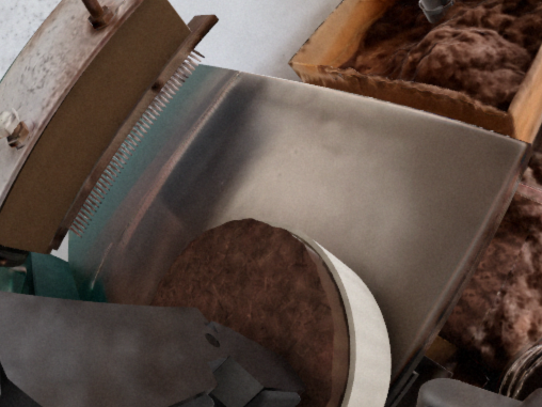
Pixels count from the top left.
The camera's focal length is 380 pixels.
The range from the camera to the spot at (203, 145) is 0.256 meters.
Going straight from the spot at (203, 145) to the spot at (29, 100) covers 0.120 meters.
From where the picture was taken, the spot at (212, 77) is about 0.297 meters away.
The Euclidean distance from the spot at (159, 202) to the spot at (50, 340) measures 0.225 meters.
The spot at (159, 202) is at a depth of 0.260 meters.
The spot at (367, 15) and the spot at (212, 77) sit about 0.401 meters from each other.
